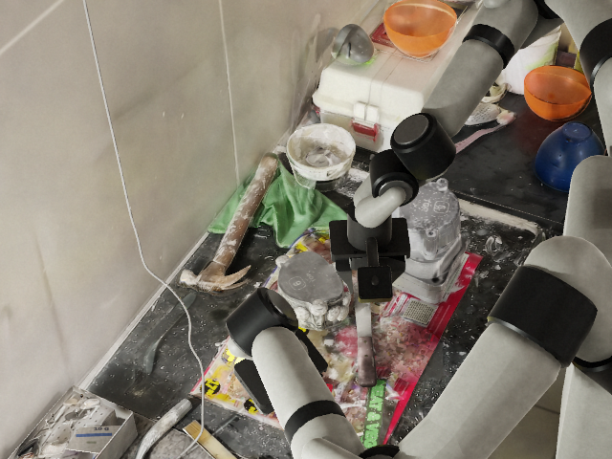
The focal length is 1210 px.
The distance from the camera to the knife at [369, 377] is 169 centimetres.
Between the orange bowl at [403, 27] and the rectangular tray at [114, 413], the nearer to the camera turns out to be the rectangular tray.
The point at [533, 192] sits 203 centimetres from the camera.
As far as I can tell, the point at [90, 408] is 164 centimetres from the camera.
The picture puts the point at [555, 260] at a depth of 111 centimetres.
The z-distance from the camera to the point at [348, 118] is 206 centimetres.
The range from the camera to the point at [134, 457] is 162 centimetres.
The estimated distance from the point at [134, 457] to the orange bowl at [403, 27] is 90 centimetres.
